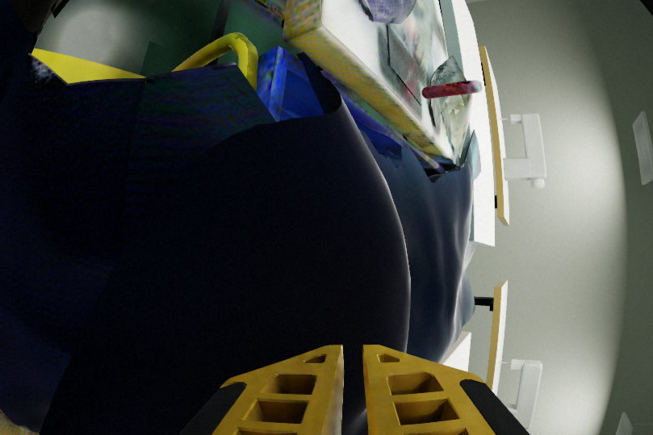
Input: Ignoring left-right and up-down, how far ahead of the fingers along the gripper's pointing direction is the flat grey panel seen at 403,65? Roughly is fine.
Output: 15 inches
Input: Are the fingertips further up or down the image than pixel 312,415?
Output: Up
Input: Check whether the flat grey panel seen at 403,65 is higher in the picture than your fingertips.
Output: Yes
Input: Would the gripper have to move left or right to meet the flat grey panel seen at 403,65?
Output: Right
